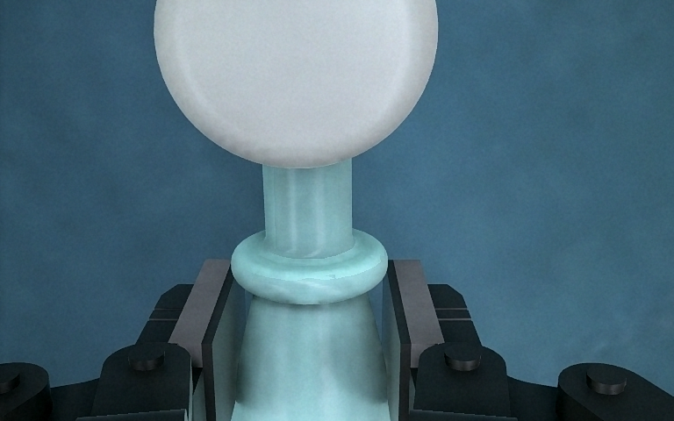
Estimate depth: the point at (186, 364). Report lengths in centimeters.
Answer:
11.1 cm
Estimate depth: the point at (397, 99). Report lengths in centimeters.
Answer:
9.5 cm
Estimate depth: the point at (297, 252). Report lengths in centimeters.
Answer:
13.2 cm
Estimate depth: the point at (26, 36). Report lengths in centimeters.
Answer:
21.9 cm
Estimate depth: the point at (462, 3). Report lengths in centimeters.
Answer:
21.9 cm
Estimate depth: the point at (112, 369). Report lengths in centimeters.
Answer:
10.9 cm
From where this photo was taken, how far away is the point at (535, 181) (centimeters)?
Answer:
22.4 cm
What's the length of the vector from the point at (397, 99) to the point at (26, 36) (centimeters)?
Answer:
15.8 cm
